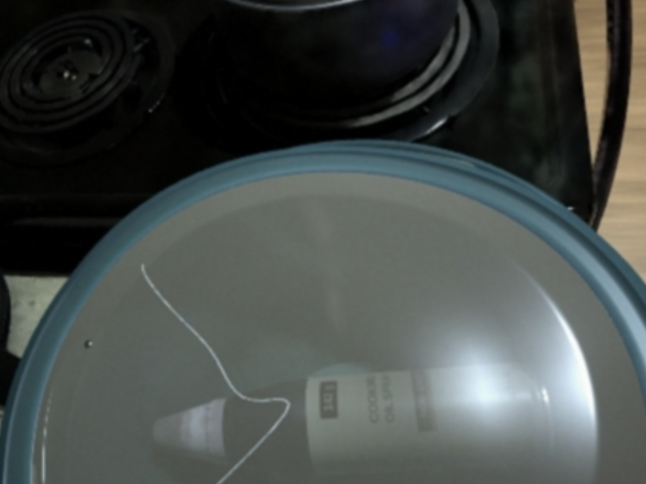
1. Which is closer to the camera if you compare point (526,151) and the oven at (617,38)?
point (526,151)
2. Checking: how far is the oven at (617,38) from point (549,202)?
32.2 centimetres
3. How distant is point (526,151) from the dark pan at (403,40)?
11.1 centimetres
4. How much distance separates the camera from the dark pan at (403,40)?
43.7 centimetres
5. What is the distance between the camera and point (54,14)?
60.5 centimetres
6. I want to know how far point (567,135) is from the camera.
43.1 centimetres
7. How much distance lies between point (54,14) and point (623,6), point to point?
52.3 centimetres
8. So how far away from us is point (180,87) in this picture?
52.3 centimetres
